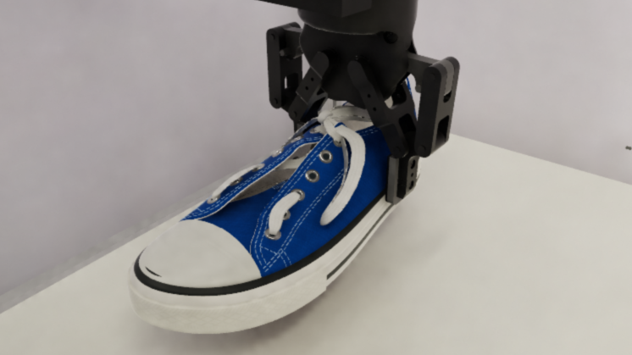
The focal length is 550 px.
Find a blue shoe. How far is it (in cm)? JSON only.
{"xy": [335, 174], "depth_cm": 34.9}
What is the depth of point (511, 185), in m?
0.526
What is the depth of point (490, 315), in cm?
37.0
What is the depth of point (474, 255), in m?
0.428
